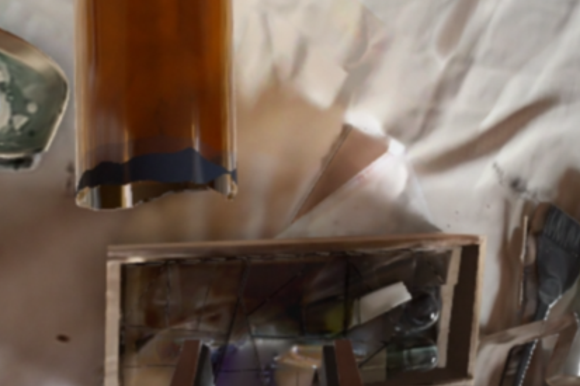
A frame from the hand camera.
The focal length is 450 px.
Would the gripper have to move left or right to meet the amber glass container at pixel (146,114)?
Left.

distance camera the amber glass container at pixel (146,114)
Approx. 18.6 cm.

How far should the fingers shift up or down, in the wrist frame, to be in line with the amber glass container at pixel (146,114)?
Up 3.9 cm.

